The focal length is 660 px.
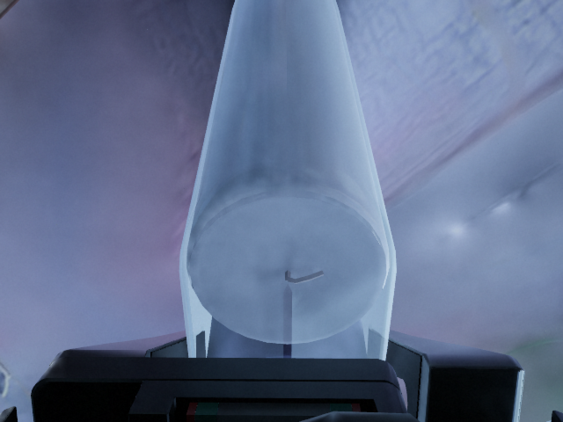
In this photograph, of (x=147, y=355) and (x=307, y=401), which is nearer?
(x=307, y=401)

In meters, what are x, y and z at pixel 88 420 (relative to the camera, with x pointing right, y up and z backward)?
(-0.036, -0.039, -0.122)

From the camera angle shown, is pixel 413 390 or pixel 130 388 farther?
pixel 413 390

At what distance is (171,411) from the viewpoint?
0.364ft

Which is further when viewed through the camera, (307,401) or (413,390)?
(413,390)

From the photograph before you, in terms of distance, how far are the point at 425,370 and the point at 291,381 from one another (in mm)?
30

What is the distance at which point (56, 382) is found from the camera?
12.0cm

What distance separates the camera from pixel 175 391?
0.378ft

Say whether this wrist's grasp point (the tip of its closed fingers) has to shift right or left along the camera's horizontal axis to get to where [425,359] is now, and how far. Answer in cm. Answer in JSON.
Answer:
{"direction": "right", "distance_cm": 2.7}

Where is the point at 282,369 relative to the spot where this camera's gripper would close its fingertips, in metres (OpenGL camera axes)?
(-0.001, 0.013, 0.083)

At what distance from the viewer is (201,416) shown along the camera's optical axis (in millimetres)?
110

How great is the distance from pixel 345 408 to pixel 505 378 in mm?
37

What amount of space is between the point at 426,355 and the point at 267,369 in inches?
1.31

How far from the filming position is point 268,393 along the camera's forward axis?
11.5cm

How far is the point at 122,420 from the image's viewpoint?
12.2cm

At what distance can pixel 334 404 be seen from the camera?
113 mm

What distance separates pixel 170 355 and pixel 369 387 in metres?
0.06

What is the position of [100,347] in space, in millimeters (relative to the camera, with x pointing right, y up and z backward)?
(-38, -29, -140)

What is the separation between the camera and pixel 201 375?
0.397 feet

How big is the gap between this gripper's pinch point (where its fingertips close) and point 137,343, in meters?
0.07

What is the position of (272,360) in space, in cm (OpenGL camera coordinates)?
(-0.2, -2.9, -12.7)

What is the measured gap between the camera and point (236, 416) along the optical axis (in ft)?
0.36
